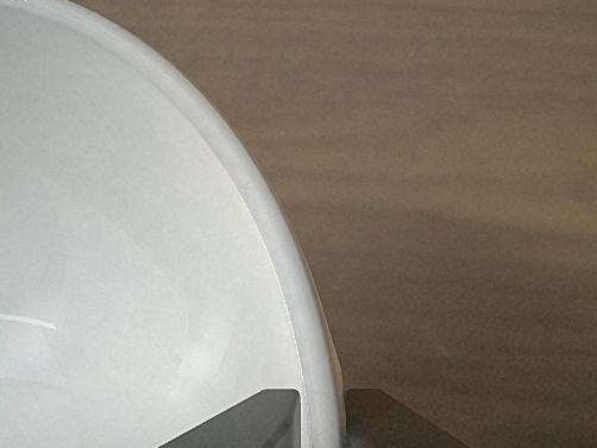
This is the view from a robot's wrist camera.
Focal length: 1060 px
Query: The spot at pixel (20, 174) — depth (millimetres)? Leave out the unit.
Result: 162
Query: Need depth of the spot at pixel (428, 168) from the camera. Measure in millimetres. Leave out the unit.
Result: 265
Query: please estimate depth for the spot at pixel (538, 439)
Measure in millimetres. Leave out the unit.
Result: 233
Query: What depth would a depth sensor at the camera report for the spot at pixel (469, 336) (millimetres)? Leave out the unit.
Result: 246
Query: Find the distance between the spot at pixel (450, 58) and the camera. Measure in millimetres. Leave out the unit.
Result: 276
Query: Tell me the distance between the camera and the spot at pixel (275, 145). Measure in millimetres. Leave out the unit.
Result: 280
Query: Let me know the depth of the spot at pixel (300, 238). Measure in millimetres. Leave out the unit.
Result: 268
